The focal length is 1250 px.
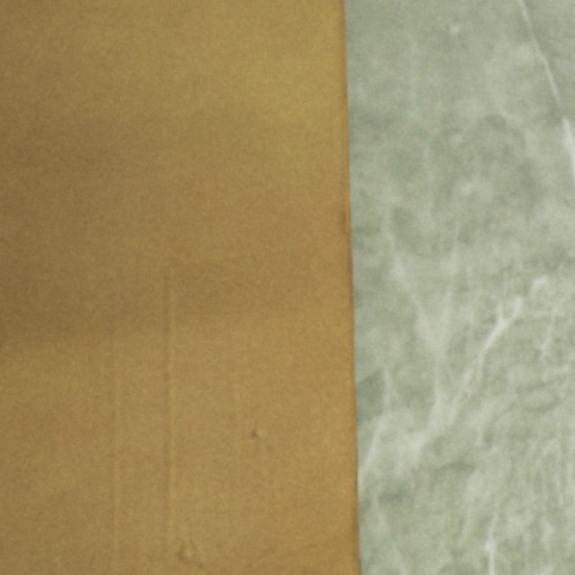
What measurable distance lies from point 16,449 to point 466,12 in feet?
0.860

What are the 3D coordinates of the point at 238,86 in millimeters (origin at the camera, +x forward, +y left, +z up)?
(362, 14, 58)

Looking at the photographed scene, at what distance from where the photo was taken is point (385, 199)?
0.450 metres

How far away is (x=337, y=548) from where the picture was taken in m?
0.344

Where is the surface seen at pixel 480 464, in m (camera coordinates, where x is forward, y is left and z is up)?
(0.442, -0.069, -0.063)

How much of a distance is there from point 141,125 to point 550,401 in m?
0.198

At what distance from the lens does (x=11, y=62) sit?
0.337 meters

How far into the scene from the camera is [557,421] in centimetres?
45.9

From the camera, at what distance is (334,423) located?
35.1cm

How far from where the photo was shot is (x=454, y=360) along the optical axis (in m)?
0.447

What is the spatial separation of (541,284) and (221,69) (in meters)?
0.170

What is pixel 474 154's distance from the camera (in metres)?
0.470

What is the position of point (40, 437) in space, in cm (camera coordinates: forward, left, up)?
(31.8, 6.3, -3.8)

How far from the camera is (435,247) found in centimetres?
45.4

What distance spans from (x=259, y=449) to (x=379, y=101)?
0.548 ft

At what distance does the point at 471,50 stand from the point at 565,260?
3.48 inches

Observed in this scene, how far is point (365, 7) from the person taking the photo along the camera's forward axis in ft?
1.524
